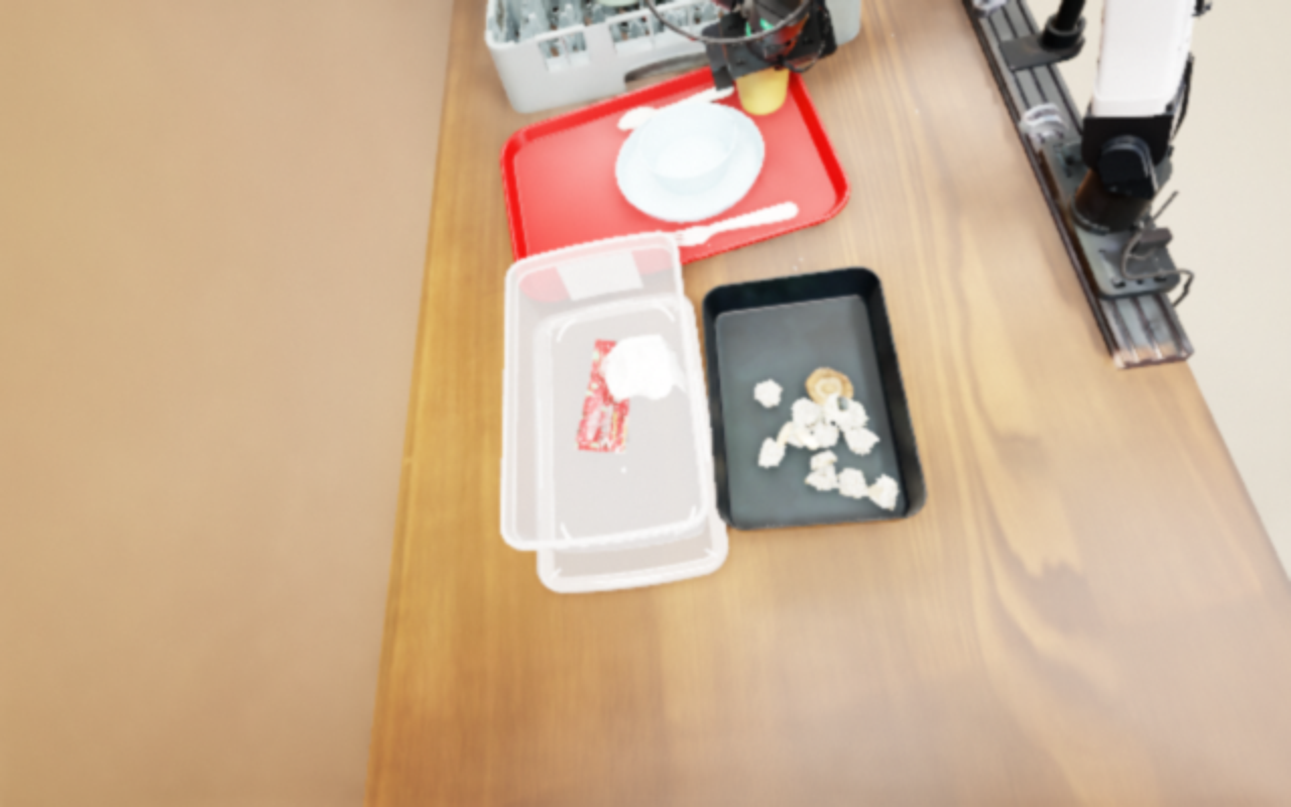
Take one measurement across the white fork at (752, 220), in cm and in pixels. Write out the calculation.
Actual size ≈ 13.6 cm
Edge pixels: (684, 238), (796, 209)
Size in the image = sqrt((796 - 684)^2 + (238 - 209)^2) = 116 px
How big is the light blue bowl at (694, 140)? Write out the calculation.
Actual size ≈ 11.7 cm
Edge pixels: (639, 149), (733, 149)
Size in the image = 733 - 639 = 94 px
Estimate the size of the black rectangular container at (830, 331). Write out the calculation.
Actual size ≈ 26.7 cm
Edge pixels: (801, 272), (824, 526)
Size in the image = sqrt((824 - 801)^2 + (526 - 272)^2) = 255 px
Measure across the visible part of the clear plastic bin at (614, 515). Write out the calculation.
Actual size ≈ 18.7 cm
Edge pixels: (502, 407), (695, 383)
Size in the image = sqrt((695 - 502)^2 + (407 - 383)^2) = 194 px
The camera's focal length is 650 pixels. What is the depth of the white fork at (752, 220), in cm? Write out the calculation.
Distance from the camera = focal length * actual size / size in the image = 650 * 13.6 / 116 = 76.2 cm
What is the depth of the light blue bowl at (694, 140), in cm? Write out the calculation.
Distance from the camera = focal length * actual size / size in the image = 650 * 11.7 / 94 = 80.9 cm
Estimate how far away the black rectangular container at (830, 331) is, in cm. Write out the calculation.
Distance from the camera = focal length * actual size / size in the image = 650 * 26.7 / 255 = 68.1 cm
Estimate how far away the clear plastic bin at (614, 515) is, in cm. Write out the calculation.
Distance from the camera = focal length * actual size / size in the image = 650 * 18.7 / 194 = 62.7 cm
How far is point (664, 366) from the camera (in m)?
0.675
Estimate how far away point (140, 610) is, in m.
0.425
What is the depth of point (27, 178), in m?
0.394
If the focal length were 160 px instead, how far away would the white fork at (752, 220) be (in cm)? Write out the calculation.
Distance from the camera = focal length * actual size / size in the image = 160 * 13.6 / 116 = 18.8 cm
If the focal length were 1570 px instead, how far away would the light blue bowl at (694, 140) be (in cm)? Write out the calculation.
Distance from the camera = focal length * actual size / size in the image = 1570 * 11.7 / 94 = 195.4 cm
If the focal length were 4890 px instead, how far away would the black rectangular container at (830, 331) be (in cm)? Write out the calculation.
Distance from the camera = focal length * actual size / size in the image = 4890 * 26.7 / 255 = 512.0 cm
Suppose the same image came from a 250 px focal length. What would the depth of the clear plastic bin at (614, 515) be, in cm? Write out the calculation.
Distance from the camera = focal length * actual size / size in the image = 250 * 18.7 / 194 = 24.1 cm
